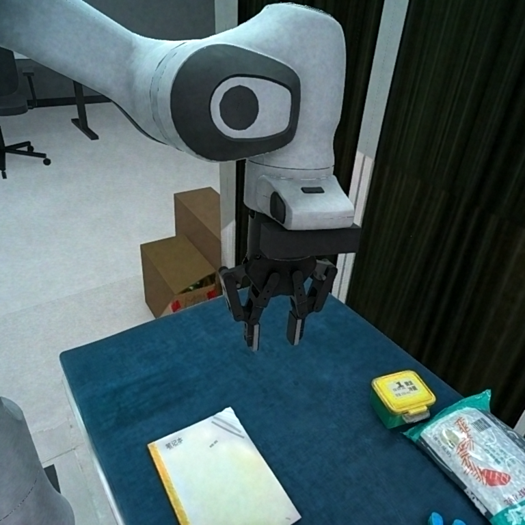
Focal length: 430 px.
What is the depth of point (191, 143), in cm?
33.8
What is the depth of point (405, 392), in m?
0.74
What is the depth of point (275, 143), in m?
0.36
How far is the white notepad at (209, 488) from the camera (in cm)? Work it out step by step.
Physical span ≈ 14.8 cm
Opposite edges: (172, 506), (265, 463)
Span in pixels = √((265 − 172)² + (506 − 463)²) = 102 px
Depth = focal length × physical span / span in pixels = 430 × 14.8 / 102 = 62.4 cm
